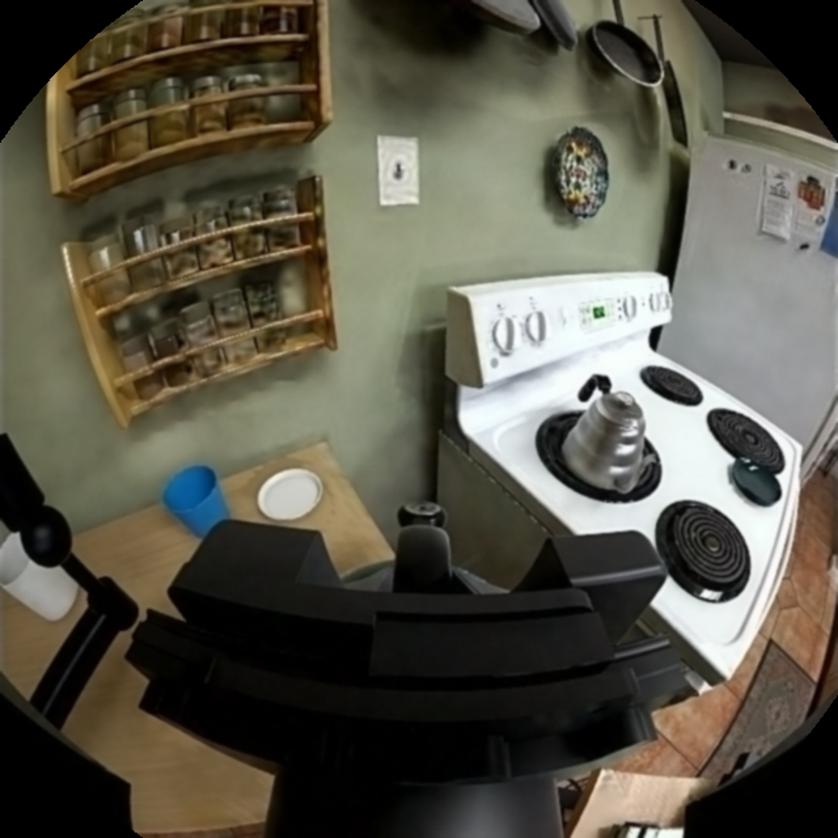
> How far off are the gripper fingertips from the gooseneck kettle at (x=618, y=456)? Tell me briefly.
Around 16.2 in, I'd say.
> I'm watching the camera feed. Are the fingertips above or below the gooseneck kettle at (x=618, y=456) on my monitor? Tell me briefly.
In the image, the fingertips are below the gooseneck kettle at (x=618, y=456).
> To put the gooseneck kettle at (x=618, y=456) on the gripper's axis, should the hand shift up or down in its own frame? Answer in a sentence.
Move down.
